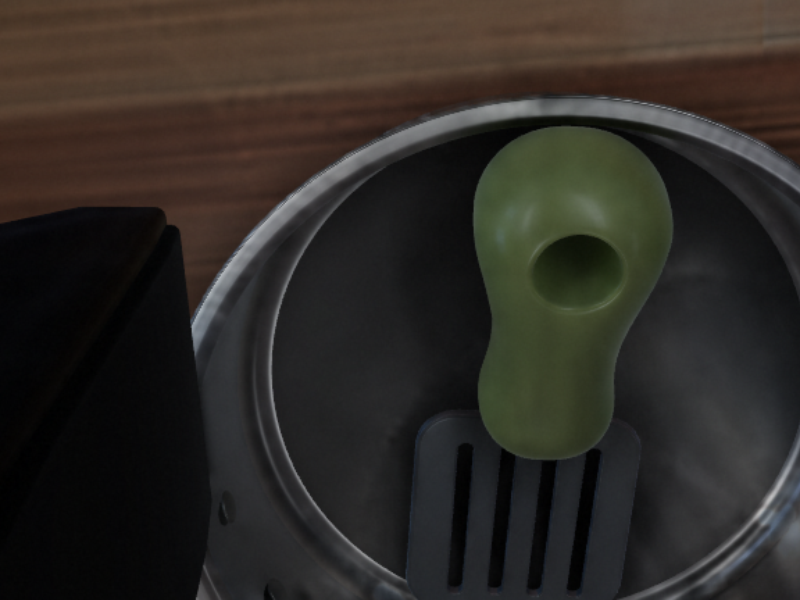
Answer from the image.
Question: aim check on the green spatula, tolerance 1 in
(Y/N)
Answer: Y.

Question: aim check on the spot at pixel [718, 534], tolerance 2 in
(Y/N)
Answer: N.

Question: aim check on the spot at pixel [635, 586], tolerance 2 in
(Y/N)
Answer: N.

Question: How far back from the lens is the green spatula (inches)? Just the number.
Answer: 5.2

Question: How much reach is still needed along the approach axis to get level with the spot at pixel [635, 586] (inches)? Just the number.
Answer: 3.7

Question: gripper pushed 8 in where it points... still short of the spot at pixel [718, 534]? (Y/N)
Answer: N.

